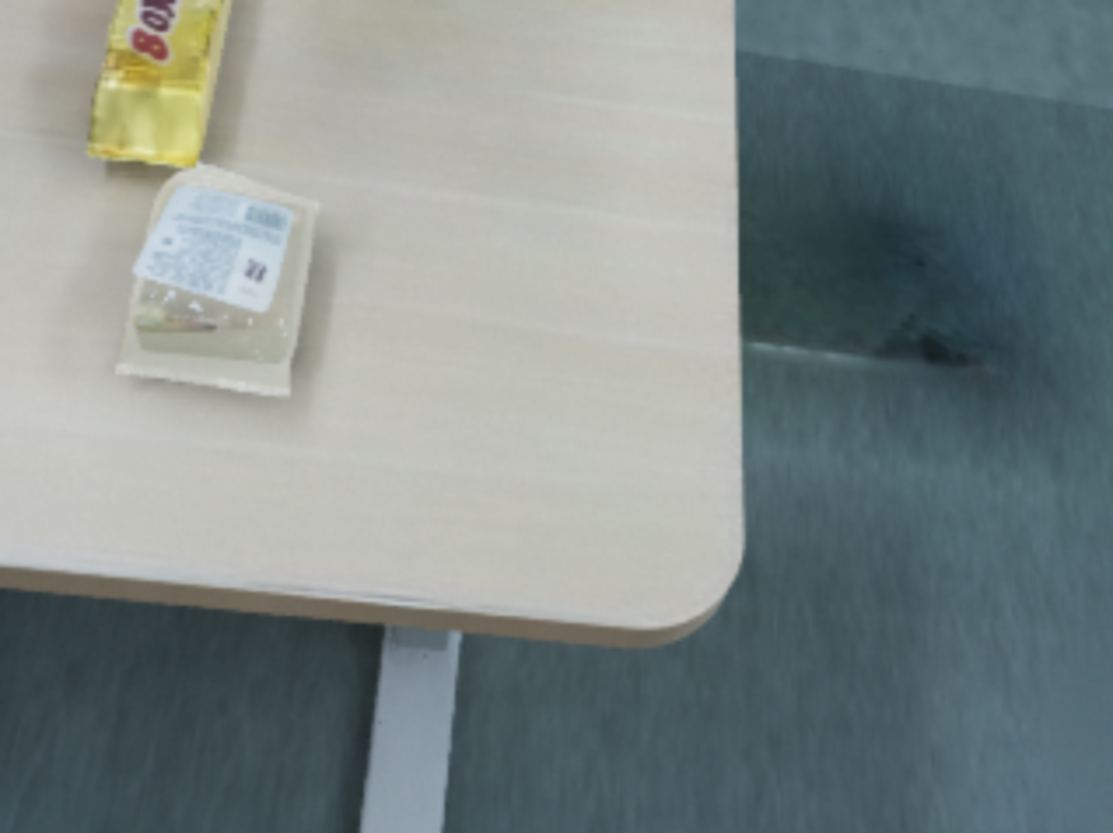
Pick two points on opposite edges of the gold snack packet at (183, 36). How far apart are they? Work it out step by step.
True size ≈ 6.2 cm
Endpoints: (112, 22), (223, 45)
Apparent size = sqrt((223 - 112)^2 + (45 - 22)^2) = 113 px
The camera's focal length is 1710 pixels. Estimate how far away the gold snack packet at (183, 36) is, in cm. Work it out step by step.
Depth = focal length * true size / apparent size = 1710 * 6.2 / 113 = 93.8 cm
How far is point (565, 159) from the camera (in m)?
1.037
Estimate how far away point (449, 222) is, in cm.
98.9
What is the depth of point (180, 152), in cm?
95.1
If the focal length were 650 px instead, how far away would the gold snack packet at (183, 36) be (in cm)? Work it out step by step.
Depth = focal length * true size / apparent size = 650 * 6.2 / 113 = 35.7 cm
